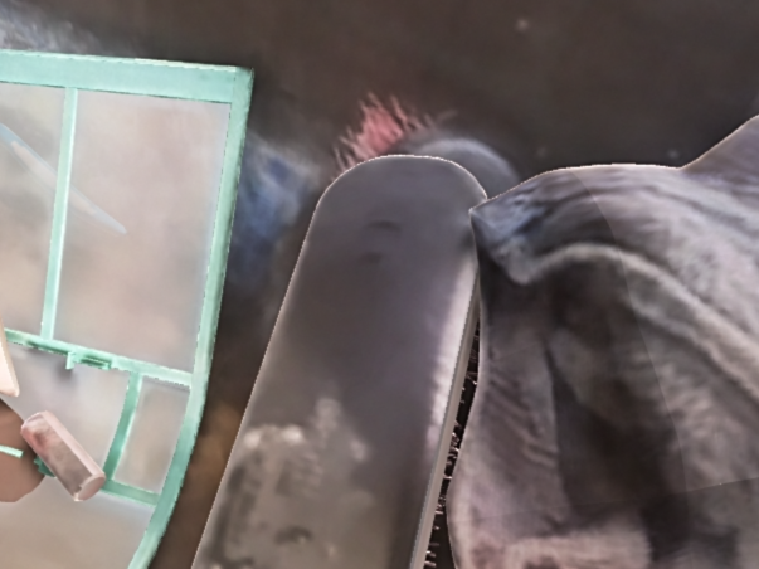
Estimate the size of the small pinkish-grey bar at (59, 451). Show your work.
Actual size ≈ 4.1 cm
Edge pixels: (31, 416), (95, 494)
Size in the image = √((95 − 31)² + (494 − 416)²) = 101 px
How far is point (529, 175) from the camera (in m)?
0.168
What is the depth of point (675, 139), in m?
0.144
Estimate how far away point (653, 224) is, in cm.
11.1
